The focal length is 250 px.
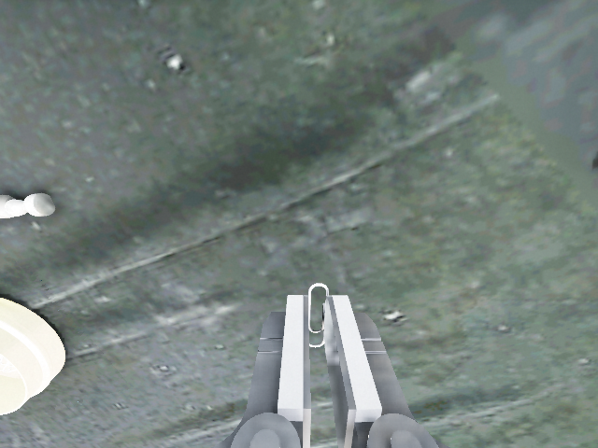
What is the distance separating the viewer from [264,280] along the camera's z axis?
0.140 m

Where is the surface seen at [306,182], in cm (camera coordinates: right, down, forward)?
(0.4, -2.0, 11.8)

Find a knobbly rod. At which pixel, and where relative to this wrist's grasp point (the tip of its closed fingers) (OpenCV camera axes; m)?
[7, 207], offset (-0.142, -0.043, 0.036)

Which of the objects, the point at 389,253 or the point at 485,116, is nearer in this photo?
the point at 485,116

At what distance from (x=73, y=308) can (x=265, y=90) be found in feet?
0.549

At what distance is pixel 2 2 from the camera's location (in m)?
0.093

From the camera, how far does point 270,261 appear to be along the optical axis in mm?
135

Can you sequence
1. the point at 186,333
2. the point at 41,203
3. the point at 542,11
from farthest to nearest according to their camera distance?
the point at 186,333 → the point at 41,203 → the point at 542,11

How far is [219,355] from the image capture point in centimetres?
16.3

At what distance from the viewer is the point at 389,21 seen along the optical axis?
0.094 metres

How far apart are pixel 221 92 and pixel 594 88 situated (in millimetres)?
153

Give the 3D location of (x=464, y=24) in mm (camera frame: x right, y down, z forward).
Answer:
(63, -76, 94)

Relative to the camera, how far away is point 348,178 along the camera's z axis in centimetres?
11.7

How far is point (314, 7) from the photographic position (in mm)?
93

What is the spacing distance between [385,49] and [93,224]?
158mm

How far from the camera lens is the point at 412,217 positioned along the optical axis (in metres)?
0.125

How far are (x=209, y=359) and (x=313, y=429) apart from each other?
0.103 metres
